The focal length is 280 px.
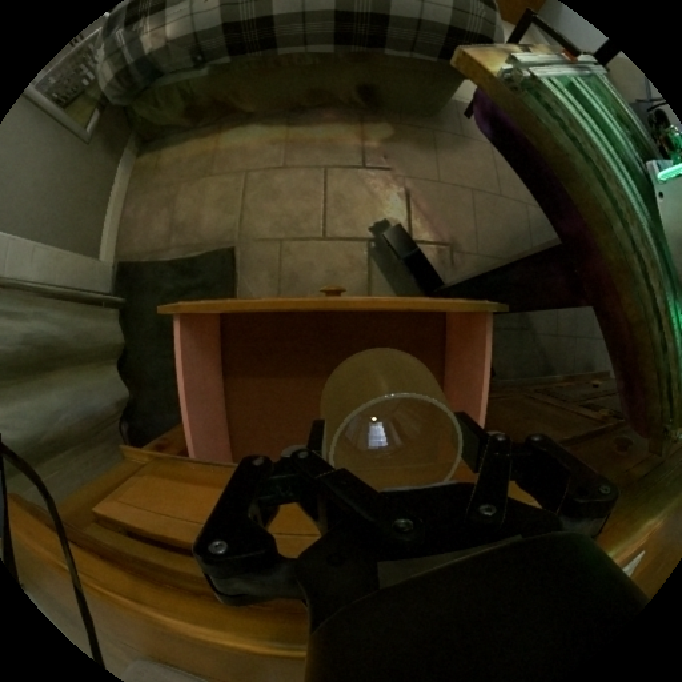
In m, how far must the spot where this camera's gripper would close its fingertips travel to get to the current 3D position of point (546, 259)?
0.34

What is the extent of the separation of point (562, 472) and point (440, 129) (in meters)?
1.33

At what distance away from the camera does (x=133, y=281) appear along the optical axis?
898 mm

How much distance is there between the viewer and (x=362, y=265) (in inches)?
36.66

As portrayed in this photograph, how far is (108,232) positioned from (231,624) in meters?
1.35

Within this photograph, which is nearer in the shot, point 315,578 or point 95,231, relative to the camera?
point 315,578

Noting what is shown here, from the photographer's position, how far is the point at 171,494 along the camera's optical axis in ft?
0.78

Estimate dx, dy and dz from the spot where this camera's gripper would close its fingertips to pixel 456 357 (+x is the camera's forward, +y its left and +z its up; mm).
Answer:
(334, -189, 21)

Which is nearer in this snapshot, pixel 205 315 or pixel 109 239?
pixel 205 315

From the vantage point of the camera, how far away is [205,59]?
451 mm

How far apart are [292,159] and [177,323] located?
86.2 centimetres

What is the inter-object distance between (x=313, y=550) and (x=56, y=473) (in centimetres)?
104.0

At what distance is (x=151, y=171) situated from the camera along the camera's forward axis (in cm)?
88.3

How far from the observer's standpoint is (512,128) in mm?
204

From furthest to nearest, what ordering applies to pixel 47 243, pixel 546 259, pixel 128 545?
1. pixel 47 243
2. pixel 546 259
3. pixel 128 545

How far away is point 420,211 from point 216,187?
79.1 centimetres

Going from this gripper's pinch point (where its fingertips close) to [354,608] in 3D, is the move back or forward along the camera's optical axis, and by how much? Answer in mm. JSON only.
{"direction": "back", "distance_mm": 132}

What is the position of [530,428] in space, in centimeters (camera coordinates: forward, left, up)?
(49.7, -42.0, -19.3)

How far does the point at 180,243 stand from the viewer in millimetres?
906

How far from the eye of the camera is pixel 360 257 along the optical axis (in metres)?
0.93

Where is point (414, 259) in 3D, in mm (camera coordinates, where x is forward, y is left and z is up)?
(812, -228, 252)

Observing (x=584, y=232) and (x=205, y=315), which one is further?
(x=205, y=315)

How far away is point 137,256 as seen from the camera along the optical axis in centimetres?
90.1

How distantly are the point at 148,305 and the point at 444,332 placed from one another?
103.7cm

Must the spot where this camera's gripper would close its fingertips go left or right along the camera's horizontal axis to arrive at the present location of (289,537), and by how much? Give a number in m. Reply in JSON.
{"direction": "left", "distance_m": 0.075}

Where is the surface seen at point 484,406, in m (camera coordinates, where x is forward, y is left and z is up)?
(0.396, -0.228, -0.105)

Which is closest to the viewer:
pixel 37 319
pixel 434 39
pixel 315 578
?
pixel 315 578
